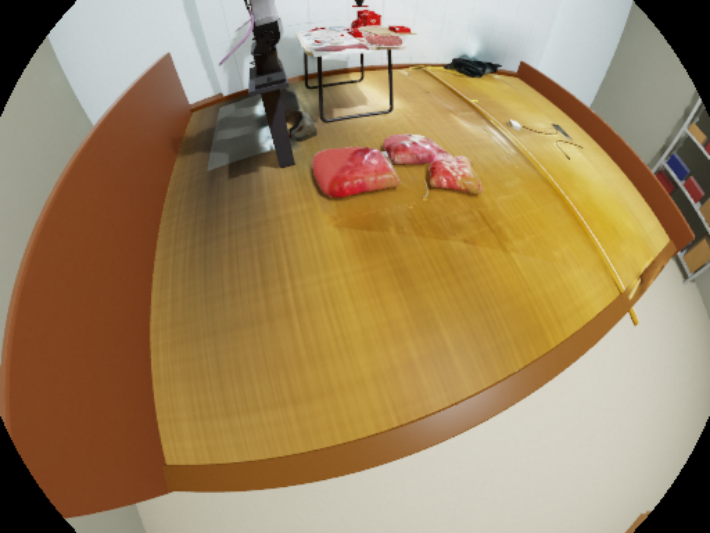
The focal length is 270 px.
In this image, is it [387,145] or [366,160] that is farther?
[387,145]

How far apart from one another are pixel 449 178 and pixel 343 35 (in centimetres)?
71.4

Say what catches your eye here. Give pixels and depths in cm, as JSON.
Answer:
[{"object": "large printed instruction sheet", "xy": [304, 34], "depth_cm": 81.8}, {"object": "black bag", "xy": [465, 68], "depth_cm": 124.8}]

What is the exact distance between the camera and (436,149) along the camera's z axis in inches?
31.46

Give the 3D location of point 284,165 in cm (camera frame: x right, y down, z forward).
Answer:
(-23.1, -33.2, 81.2)

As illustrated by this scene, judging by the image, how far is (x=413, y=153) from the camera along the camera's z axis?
787 mm

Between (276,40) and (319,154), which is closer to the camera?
(276,40)

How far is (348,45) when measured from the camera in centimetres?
67.7

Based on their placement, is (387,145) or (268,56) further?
(387,145)

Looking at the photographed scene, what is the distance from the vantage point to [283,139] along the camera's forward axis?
0.723m

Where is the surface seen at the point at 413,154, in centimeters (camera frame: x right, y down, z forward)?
(18.9, -35.8, 78.6)

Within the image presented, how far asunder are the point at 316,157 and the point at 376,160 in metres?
0.186

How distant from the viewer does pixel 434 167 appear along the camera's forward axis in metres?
0.755

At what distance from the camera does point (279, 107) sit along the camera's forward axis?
2.053 feet

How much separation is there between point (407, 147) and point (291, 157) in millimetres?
376

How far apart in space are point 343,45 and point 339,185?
52.4cm

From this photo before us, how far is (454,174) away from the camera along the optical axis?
73.5cm

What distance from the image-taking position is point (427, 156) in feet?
2.600
